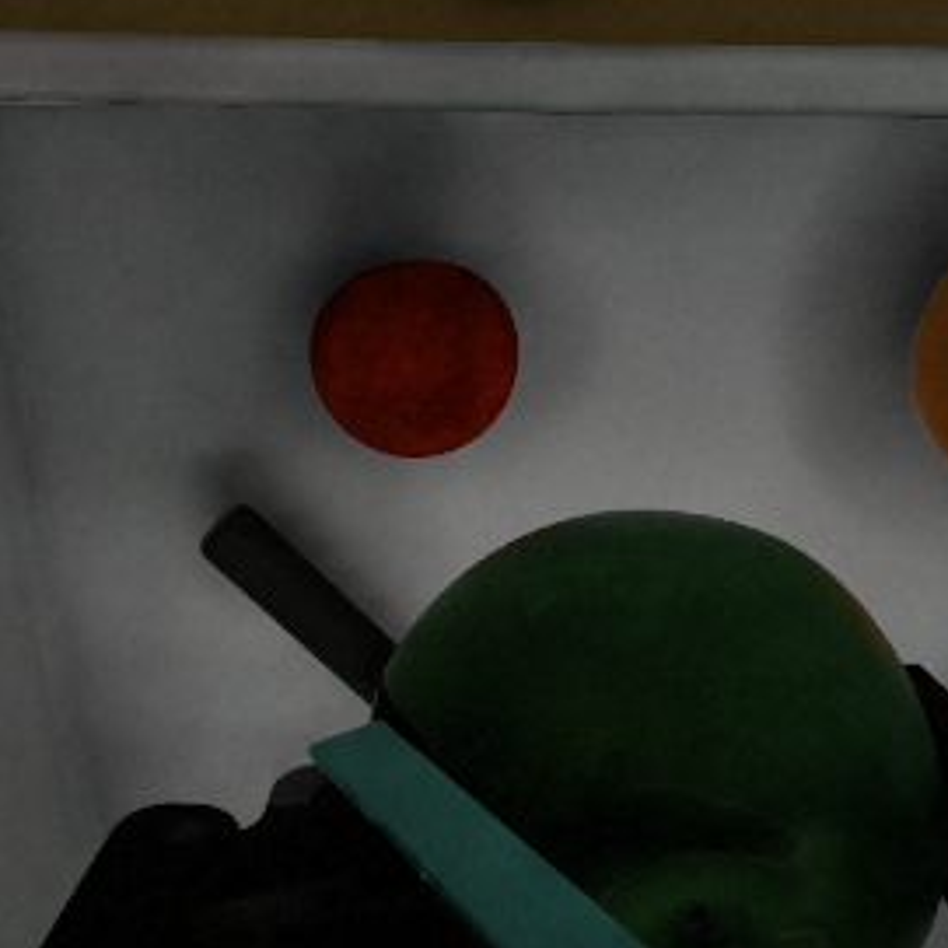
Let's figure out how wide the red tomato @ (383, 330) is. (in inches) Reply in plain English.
From the image, the width of the red tomato @ (383, 330) is estimated at 1.9 in.
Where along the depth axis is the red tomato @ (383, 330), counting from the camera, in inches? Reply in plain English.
The camera sees the red tomato @ (383, 330) at a depth of 8.7 in.
